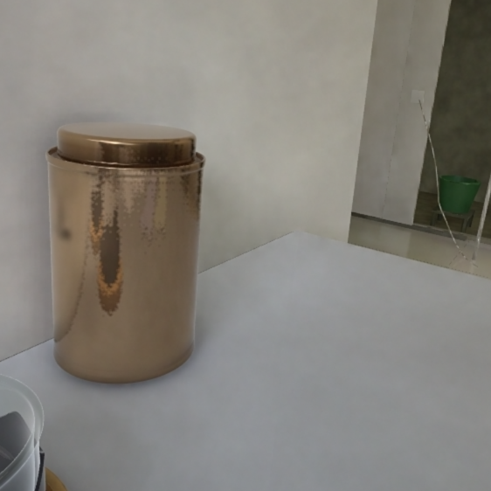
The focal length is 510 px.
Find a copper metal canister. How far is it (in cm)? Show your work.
Pixel: (134, 259)
Edges: (50, 263), (198, 269)
Apparent span = √((198 - 50)² + (269 - 263)²) = 148 px
Actual span ≈ 8.4 cm
Distance = focal length · actual span / apparent span = 510 · 8.4 / 148 = 28.9 cm
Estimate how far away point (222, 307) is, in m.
0.402
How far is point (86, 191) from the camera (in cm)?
26.2
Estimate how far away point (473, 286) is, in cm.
48.8
